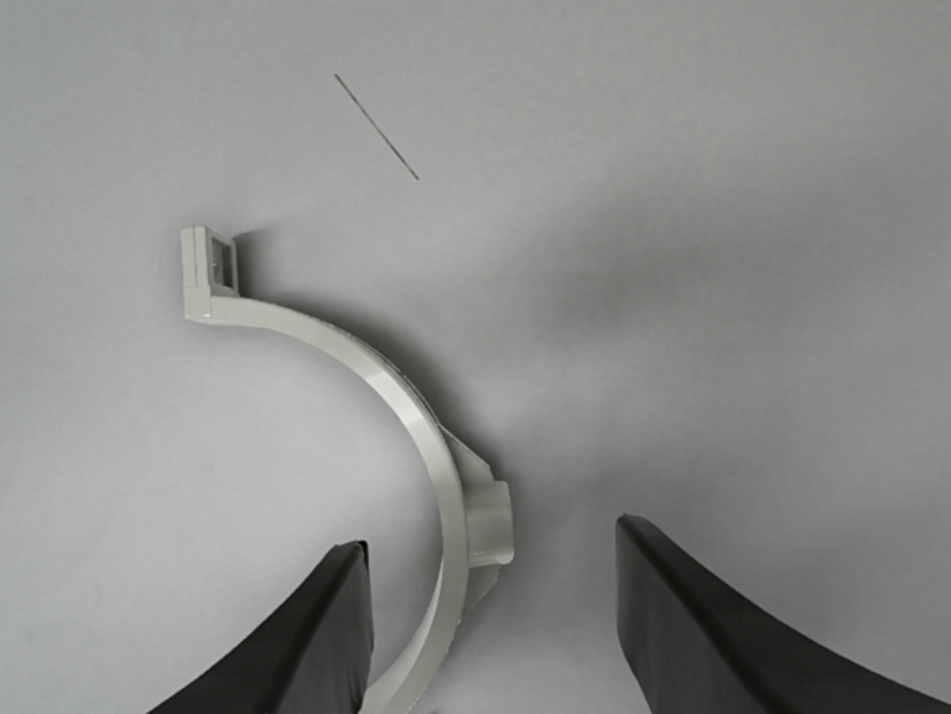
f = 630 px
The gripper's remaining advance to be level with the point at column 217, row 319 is 36 mm.
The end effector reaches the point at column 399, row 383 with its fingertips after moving 20 mm left, 27 mm up and 32 mm forward.
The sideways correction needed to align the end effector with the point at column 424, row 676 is 15 mm left.
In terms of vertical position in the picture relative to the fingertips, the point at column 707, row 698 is further down.
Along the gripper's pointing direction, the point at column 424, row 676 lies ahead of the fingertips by 11 mm.
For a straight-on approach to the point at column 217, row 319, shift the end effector 60 mm left and 41 mm up.
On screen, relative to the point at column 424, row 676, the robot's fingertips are higher.
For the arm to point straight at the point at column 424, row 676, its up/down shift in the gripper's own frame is 36 mm down.
